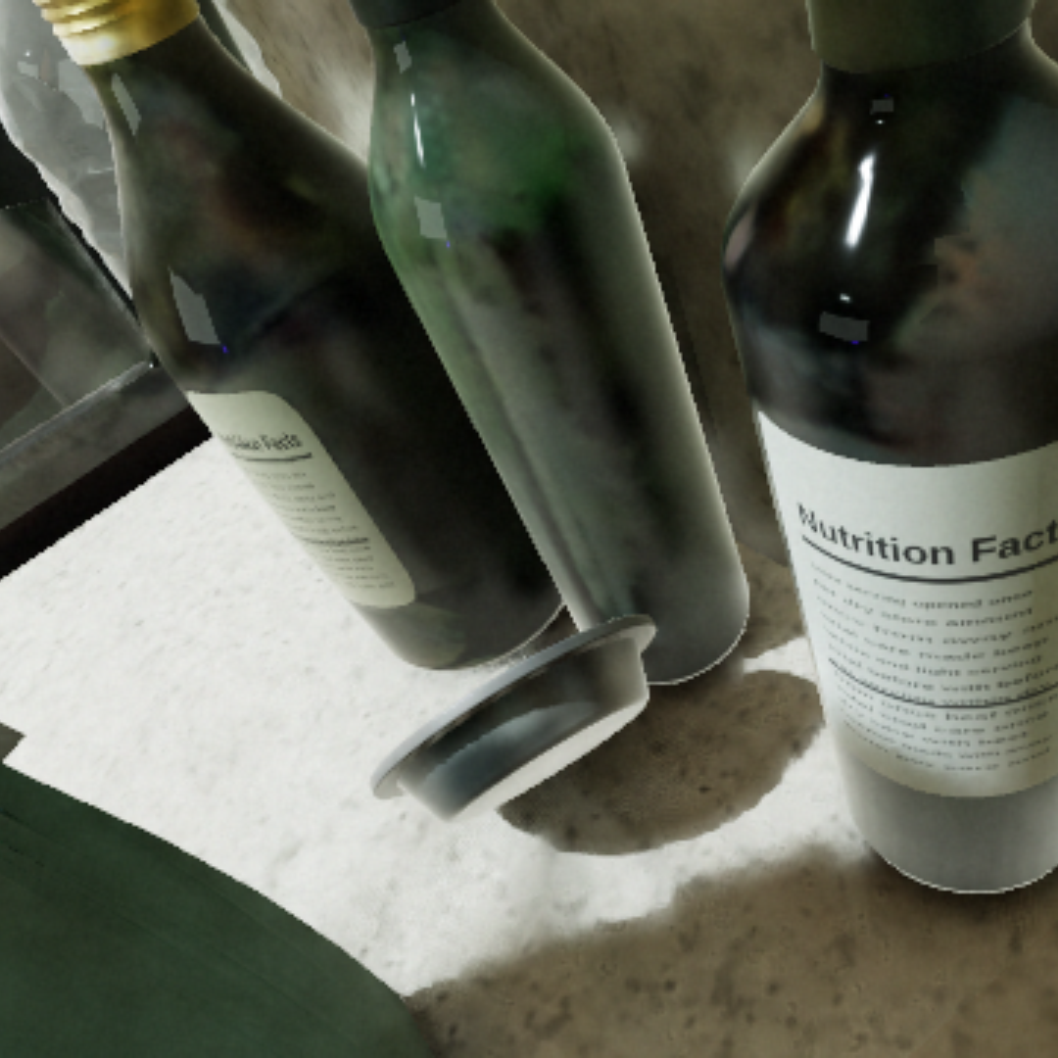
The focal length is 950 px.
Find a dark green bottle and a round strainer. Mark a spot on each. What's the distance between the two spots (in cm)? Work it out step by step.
Dark green bottle: pixel (609, 512), depth ≈ 28.2 cm
Round strainer: pixel (545, 730), depth ≈ 25.7 cm
Offset across the image ≈ 6.1 cm
Depth offset = 28.2 - 25.7 = 2.5 cm
Total distance = √(offset across the image² + depth offset²) = √(6.1² + 2.5²) = 6.6 cm
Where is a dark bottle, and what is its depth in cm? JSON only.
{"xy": [950, 248], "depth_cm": 13.1}
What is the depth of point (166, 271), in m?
0.258
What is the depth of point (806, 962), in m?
0.270
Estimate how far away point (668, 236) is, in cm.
28.6
